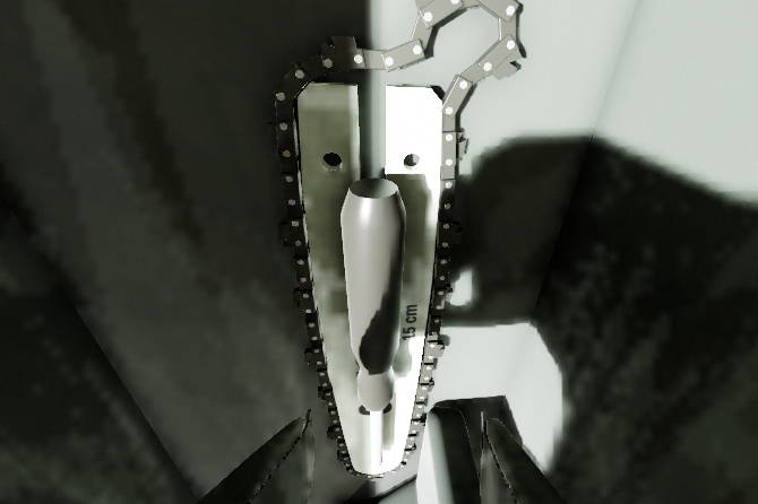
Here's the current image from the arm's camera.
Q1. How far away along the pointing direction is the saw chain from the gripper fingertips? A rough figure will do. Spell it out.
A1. one centimetre

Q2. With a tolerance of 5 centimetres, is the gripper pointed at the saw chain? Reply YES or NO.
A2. NO

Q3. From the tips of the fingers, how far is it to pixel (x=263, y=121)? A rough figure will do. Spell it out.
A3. eight centimetres

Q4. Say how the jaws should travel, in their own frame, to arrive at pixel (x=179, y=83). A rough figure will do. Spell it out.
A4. five centimetres left, eight centimetres up, one centimetre forward

